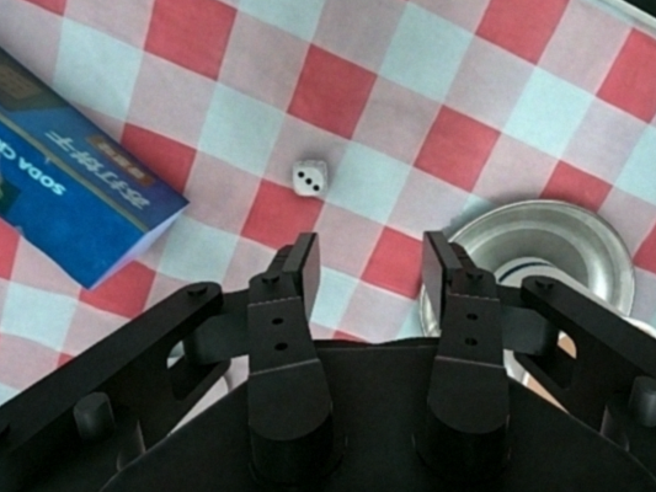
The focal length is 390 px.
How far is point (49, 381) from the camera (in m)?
0.073
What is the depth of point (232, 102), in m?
0.221
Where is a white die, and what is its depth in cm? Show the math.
Pixel: (315, 172)
Edge pixels: (310, 159), (310, 195)
Size in the image = 195 − 159 = 36 px
Actual size ≈ 2.0 cm
Distance = focal length × actual size / size in the image = 390 × 2.0 / 36 = 21.7 cm
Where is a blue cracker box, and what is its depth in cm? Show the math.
Pixel: (95, 218)
Edge pixels: (5, 221), (89, 119)
Size in the image = √((89 − 5)² + (221 − 119)²) = 132 px
Actual size ≈ 6.5 cm
Distance = focal length × actual size / size in the image = 390 × 6.5 / 132 = 19.2 cm
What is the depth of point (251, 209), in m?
0.239
